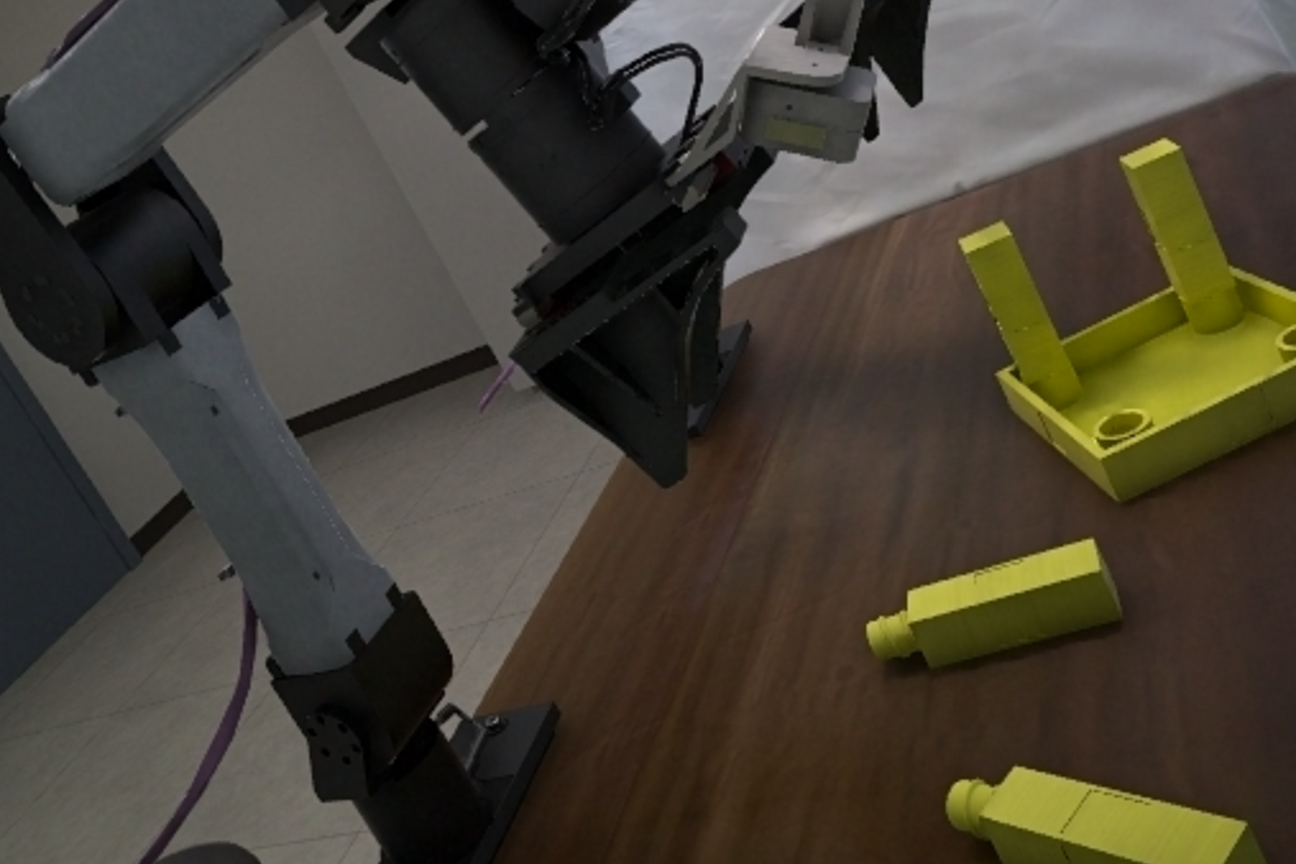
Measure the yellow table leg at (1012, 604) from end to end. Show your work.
Physical size ≈ 12.6 cm
Edges: (872, 645), (1111, 577)
Size in pixels = √((1111 − 872)² + (645 − 577)²) = 248 px
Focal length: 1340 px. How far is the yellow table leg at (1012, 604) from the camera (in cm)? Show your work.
Distance from the camera = focal length × physical size ÷ size in pixels = 1340 × 12.6 ÷ 248 = 68.1 cm
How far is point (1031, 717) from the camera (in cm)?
63.2
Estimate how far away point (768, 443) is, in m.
1.058
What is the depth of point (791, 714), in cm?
72.6
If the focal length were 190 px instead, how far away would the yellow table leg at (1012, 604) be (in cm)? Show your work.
Distance from the camera = focal length × physical size ÷ size in pixels = 190 × 12.6 ÷ 248 = 9.7 cm
